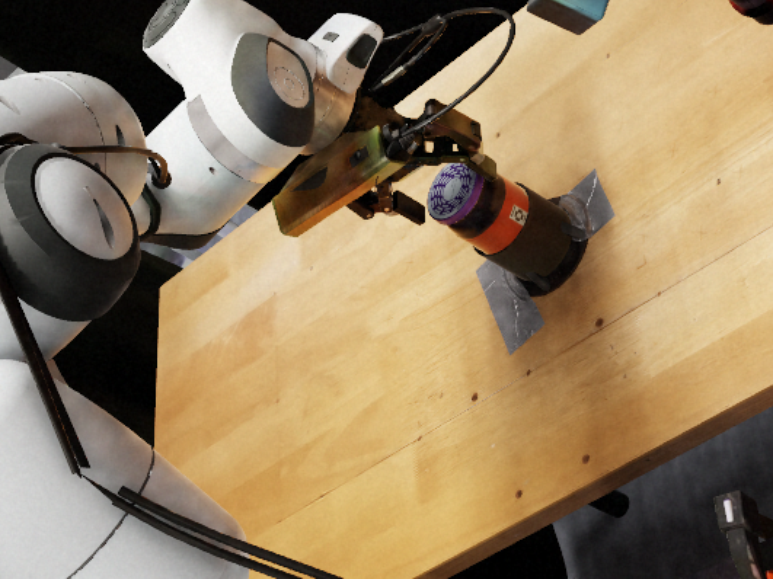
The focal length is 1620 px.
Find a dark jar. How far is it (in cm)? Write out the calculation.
Location: (489, 217)
Endpoints: (471, 244), (517, 185)
Size in pixels = sqrt((517 - 471)^2 + (244 - 185)^2) = 75 px
Real size: about 7.1 cm
Depth = focal length * real size / size in pixels = 1620 * 7.1 / 75 = 153.4 cm
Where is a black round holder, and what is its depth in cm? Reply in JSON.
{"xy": [529, 269], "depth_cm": 154.3}
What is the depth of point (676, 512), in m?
2.456
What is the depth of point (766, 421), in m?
2.402
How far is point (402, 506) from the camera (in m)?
1.580
